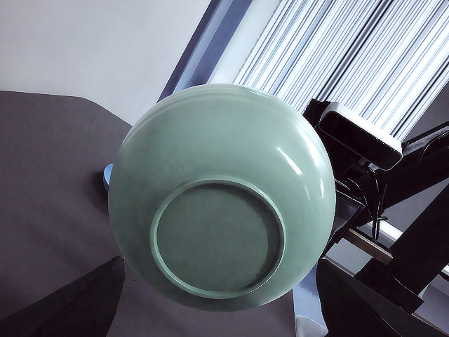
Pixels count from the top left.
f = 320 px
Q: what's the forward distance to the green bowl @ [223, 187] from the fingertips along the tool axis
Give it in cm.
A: 2.0cm
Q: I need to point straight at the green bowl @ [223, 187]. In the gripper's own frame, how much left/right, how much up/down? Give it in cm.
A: right: 0.1cm, then up: 2.6cm
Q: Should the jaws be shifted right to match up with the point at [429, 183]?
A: yes
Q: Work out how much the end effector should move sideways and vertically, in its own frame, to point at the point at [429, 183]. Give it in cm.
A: right: 24.3cm, then down: 5.3cm
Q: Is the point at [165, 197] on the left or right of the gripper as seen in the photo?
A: left
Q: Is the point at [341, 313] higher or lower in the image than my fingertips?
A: lower
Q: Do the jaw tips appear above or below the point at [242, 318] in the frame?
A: above
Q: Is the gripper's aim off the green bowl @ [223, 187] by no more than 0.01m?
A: no
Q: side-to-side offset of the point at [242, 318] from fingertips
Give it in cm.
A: right: 2.3cm
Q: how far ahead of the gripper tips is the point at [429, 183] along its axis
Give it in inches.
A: 10.1in
